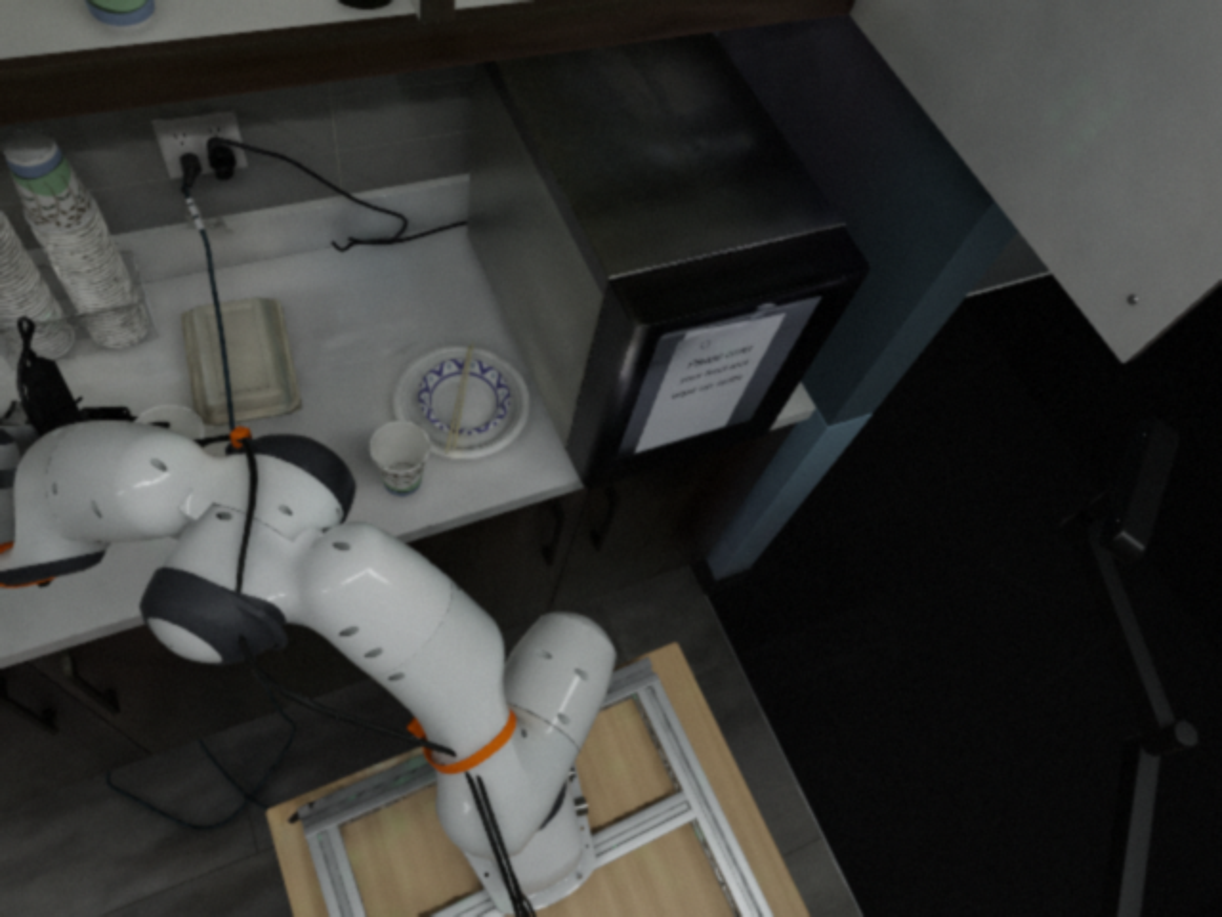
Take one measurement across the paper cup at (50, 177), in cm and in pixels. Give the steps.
True span: about 7.7 cm
Opposite edges: (21, 197), (70, 164)
Span in pixels = sqrt((70 - 21)^2 + (197 - 164)^2) = 59 px
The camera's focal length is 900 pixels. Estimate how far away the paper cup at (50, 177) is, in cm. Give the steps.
Depth = focal length * true span / span in pixels = 900 * 7.7 / 59 = 117.5 cm
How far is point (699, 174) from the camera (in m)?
1.25
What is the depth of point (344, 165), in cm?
152.0
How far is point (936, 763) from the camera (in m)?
2.25
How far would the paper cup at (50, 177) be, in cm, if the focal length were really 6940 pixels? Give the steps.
Depth = focal length * true span / span in pixels = 6940 * 7.7 / 59 = 905.7 cm
